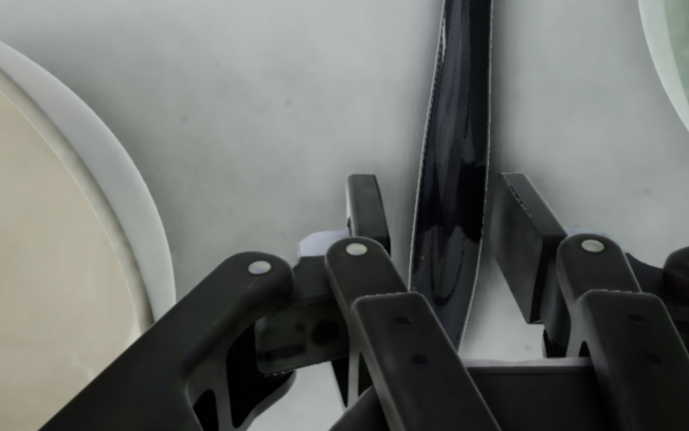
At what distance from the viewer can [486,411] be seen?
8.1 cm

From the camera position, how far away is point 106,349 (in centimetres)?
19.2

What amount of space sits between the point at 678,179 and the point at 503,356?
2.75 inches

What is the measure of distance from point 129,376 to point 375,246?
0.05 metres

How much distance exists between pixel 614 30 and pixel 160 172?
0.13 m

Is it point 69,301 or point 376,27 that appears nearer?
point 376,27

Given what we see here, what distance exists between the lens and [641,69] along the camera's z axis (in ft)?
0.56

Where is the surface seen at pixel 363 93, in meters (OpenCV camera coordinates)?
(0.005, -0.033, 0.179)

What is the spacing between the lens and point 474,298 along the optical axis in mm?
192

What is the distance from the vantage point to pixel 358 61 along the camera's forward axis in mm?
177

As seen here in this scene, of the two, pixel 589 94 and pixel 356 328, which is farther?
pixel 589 94

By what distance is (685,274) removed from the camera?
0.12 meters

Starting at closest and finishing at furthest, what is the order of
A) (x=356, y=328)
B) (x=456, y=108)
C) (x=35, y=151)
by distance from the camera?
1. (x=356, y=328)
2. (x=456, y=108)
3. (x=35, y=151)

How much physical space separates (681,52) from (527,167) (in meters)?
0.08

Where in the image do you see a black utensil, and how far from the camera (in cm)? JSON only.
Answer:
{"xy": [439, 223], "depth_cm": 17.1}

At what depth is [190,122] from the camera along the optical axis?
18.4 cm

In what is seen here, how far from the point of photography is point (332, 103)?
0.590ft

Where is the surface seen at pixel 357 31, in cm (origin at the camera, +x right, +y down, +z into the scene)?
(0.3, -4.9, 17.5)
